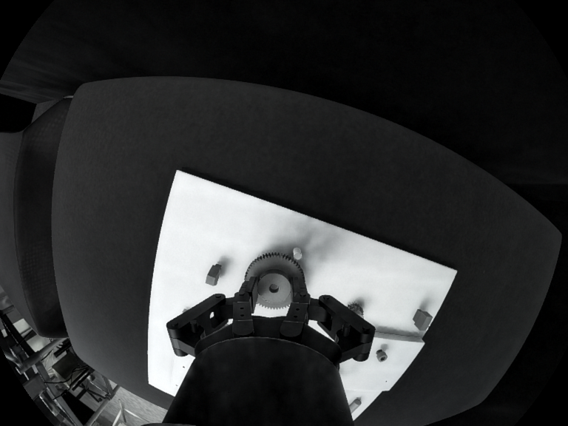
(1) From the large gray gear located at <266, 269>, how far is the spot at pixel <495, 275>, in cm? Format: JSON
Solution: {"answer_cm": 39}
(2) From the spot at pixel <197, 82>, how far is the spot at pixel <273, 166>, in cm? Format: JSON
Solution: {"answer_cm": 14}
(3) From the spot at pixel <383, 291>, how far is the spot at pixel <160, 240>, in cm? Format: JSON
Solution: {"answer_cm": 27}
(4) From the spot at pixel <382, 292>, how far is the spot at pixel <321, 347>, in cm? Format: JSON
Solution: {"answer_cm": 16}
(5) What's the depth to the large gray gear located at <266, 269>, in cm? Format: JSON
Solution: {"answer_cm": 21}
